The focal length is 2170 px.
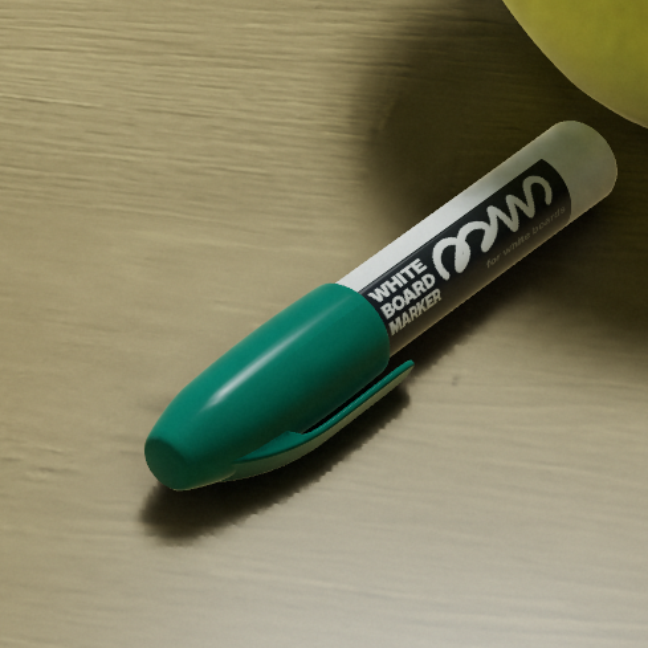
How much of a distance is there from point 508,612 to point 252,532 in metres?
0.05

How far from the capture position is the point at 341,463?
0.39 m

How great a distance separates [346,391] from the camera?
1.276ft

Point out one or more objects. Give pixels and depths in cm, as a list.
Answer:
- whiteboard marker [481, 231]: 41.5 cm

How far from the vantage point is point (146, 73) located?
0.48 metres

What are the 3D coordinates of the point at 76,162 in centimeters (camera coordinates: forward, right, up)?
(45.8, -5.2, 3.4)

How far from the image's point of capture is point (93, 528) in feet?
1.22

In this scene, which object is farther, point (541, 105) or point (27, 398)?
point (541, 105)

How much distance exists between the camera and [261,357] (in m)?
0.38

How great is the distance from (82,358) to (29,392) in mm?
13

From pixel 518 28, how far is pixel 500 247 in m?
0.10

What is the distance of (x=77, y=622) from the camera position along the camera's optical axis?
356 mm

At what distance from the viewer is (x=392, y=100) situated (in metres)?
0.48

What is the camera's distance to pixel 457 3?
0.51 metres

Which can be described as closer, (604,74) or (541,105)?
(604,74)

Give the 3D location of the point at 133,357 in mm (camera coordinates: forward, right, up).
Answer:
(408, -36, -6)

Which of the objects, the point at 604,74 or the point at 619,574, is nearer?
the point at 619,574

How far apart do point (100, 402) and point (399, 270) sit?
6.0 cm
